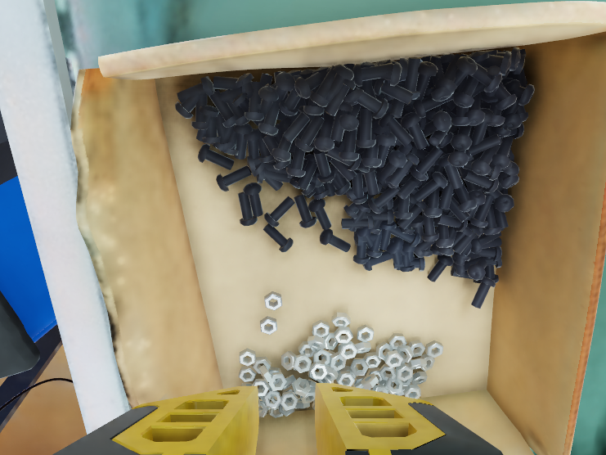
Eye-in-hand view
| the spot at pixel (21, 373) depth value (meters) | 0.868 |
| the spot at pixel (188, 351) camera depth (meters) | 0.170 |
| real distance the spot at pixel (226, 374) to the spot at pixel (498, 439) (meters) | 0.117 |
